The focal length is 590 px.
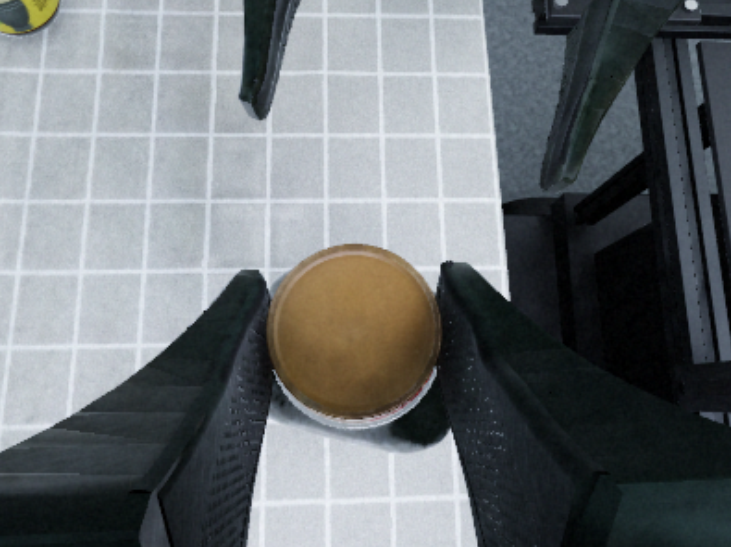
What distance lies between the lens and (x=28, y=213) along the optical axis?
0.386 meters

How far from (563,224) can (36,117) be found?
76.3 centimetres

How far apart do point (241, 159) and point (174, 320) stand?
11.6 centimetres

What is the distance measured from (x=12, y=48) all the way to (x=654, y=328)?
731mm

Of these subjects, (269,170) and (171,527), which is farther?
(269,170)

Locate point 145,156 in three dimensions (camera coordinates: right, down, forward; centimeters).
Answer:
(-14.8, -7.9, 39.7)

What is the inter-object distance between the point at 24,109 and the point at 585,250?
2.562 feet

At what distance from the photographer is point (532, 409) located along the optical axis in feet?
0.222

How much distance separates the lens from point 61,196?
1.276ft

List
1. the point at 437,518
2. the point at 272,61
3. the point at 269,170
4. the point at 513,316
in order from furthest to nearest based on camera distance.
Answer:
the point at 269,170
the point at 437,518
the point at 272,61
the point at 513,316

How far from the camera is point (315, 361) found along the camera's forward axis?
105 mm

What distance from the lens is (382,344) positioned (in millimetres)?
106

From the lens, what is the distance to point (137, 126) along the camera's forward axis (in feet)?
1.317

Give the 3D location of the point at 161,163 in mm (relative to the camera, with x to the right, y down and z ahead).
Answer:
(-137, -74, 396)

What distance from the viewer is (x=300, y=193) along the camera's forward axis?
15.61 inches

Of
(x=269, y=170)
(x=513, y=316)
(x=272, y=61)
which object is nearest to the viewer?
(x=513, y=316)

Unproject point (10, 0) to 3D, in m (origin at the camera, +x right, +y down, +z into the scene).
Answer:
(-0.225, -0.173, 0.371)

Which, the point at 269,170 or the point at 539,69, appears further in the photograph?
the point at 539,69

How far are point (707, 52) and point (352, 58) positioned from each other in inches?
10.81

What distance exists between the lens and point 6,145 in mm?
393

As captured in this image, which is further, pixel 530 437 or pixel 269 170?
pixel 269 170

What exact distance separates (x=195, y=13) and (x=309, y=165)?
0.469 ft

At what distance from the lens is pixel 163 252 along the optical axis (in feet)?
1.261
